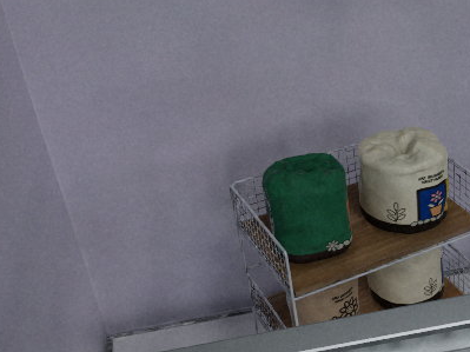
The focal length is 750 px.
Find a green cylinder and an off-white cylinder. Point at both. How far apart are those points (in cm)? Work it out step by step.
Green cylinder: at (306, 220), depth: about 100.5 cm
Off-white cylinder: at (397, 165), depth: about 100.7 cm
Gap across the image: about 14.3 cm
Depth gap = 100.7 - 100.5 = 0.2 cm
Straight-line distance = sqrt(gap across the image^2 + depth gap^2) = sqrt(14.3^2 + 0.2^2) = 14.3 cm
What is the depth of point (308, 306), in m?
1.072
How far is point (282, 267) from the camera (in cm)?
100.5
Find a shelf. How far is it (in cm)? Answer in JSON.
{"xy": [372, 253], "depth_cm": 103.0}
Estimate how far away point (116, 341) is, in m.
1.575
